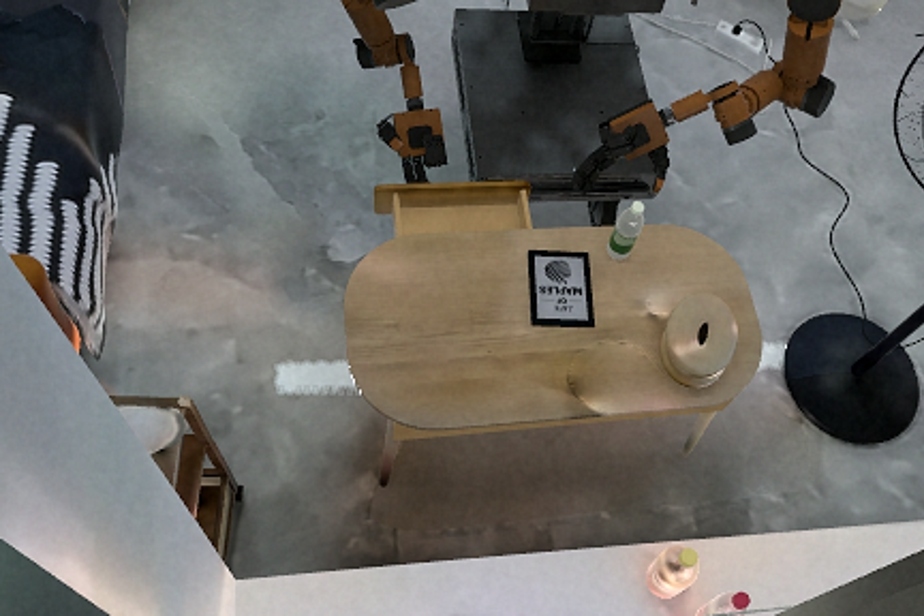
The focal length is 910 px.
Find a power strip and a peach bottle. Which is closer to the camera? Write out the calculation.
Power strip: pixel (732, 37), depth ≈ 336.8 cm
Peach bottle: pixel (661, 572), depth ≈ 188.0 cm
Depths: 188.0 < 336.8
Answer: peach bottle
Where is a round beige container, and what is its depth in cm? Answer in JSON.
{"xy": [683, 379], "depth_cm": 213.6}
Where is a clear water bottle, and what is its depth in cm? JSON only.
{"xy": [632, 229], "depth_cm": 216.5}
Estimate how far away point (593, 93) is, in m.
2.623
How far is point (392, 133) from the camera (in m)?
2.354
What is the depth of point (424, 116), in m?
2.444
